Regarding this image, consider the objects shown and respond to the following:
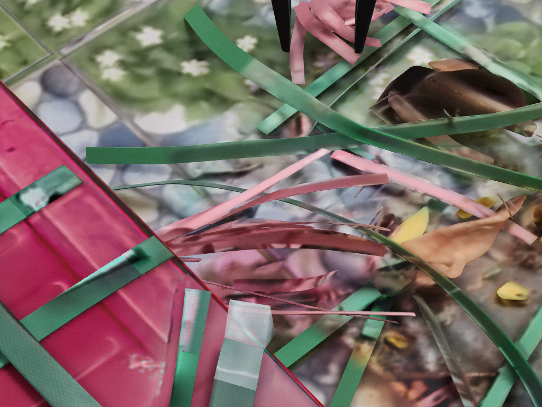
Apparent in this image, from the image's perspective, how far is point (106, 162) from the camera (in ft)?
4.688

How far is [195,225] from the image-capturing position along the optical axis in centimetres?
128.1

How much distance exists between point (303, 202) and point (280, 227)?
0.098 meters

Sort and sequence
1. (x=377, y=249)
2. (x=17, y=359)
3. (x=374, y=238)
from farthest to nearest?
(x=374, y=238)
(x=377, y=249)
(x=17, y=359)

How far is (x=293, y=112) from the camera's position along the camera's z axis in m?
1.462

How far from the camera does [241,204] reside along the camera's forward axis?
4.252 ft

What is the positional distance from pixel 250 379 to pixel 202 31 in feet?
2.645

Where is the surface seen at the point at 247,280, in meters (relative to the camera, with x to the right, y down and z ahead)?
(-0.018, 0.060, 1.278)

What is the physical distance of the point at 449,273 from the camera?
1.328 metres

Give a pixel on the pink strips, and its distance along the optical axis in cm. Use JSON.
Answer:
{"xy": [299, 235], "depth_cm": 124.1}

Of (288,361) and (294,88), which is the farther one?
(294,88)

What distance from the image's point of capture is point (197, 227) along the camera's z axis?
128.0cm

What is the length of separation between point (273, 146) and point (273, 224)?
0.606 feet

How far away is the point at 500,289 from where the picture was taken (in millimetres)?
1346

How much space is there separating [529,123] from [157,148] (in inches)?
12.60

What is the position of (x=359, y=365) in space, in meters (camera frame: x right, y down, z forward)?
(0.071, 0.129, 1.303)

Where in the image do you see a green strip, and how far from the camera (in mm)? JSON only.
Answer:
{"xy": [97, 291], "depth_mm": 761}

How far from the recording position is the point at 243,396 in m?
0.725

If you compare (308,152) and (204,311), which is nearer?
(204,311)
